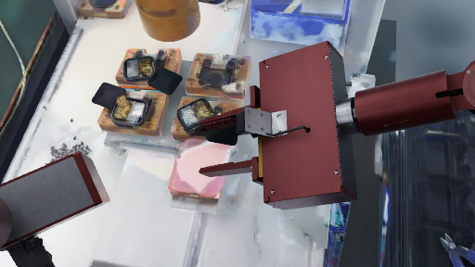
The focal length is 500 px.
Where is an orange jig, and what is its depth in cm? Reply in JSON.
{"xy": [216, 72], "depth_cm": 71.2}
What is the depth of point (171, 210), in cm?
64.3
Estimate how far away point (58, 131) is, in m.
0.746
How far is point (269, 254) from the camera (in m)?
0.631
